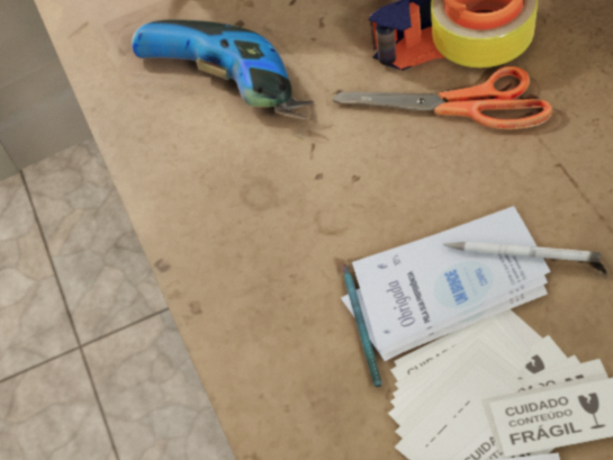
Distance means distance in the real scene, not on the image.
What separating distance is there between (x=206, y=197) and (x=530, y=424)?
381 millimetres

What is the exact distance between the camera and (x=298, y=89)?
1.08 metres

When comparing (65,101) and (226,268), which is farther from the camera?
(65,101)

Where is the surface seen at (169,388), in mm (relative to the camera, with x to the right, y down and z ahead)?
(-267, 309, 1967)

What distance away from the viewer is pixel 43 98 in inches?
86.20

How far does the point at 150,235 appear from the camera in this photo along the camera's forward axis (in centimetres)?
99.9

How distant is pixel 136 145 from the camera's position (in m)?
1.06

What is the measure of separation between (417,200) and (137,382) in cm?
114.0

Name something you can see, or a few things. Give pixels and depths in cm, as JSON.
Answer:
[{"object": "fragile label", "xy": [589, 399], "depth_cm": 84.8}, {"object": "blue electric scissors", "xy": [197, 37], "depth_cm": 108.4}, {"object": "orange handled scissors", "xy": [492, 99], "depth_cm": 102.2}, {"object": "thank you card", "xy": [407, 272], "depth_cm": 93.1}]

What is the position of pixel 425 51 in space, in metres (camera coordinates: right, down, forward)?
(0.122, -0.185, 1.076)

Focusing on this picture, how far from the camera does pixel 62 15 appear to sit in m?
1.19

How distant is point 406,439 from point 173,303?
10.01 inches

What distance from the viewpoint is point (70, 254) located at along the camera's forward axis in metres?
2.17

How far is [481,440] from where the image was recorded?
0.84 meters

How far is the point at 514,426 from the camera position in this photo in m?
0.84

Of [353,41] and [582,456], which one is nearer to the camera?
[582,456]

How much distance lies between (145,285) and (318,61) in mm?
1108

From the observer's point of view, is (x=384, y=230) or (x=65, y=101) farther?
(x=65, y=101)
